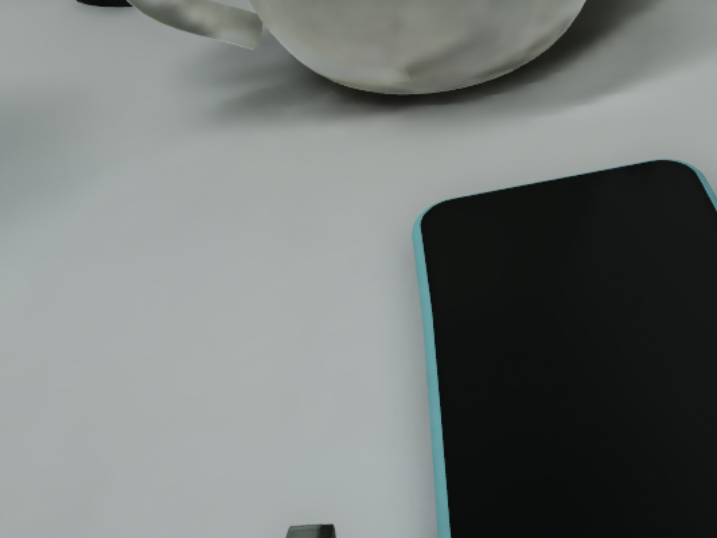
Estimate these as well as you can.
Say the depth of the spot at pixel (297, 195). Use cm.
28.3 cm
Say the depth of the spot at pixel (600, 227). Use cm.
22.9 cm
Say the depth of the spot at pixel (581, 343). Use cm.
20.1 cm
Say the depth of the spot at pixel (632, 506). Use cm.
16.9 cm
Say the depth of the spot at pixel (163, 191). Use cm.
29.9 cm
